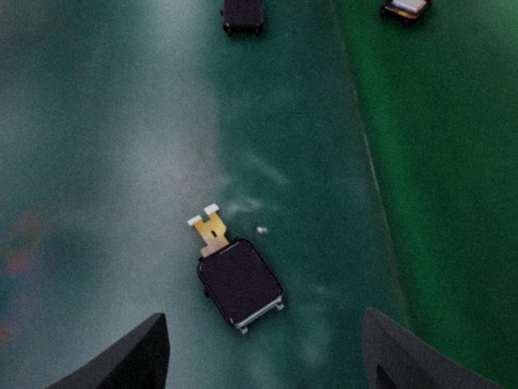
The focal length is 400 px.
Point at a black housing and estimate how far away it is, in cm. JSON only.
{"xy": [278, 303], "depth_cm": 22.6}
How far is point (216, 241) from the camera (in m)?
0.247
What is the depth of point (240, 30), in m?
0.359
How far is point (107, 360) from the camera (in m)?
0.080
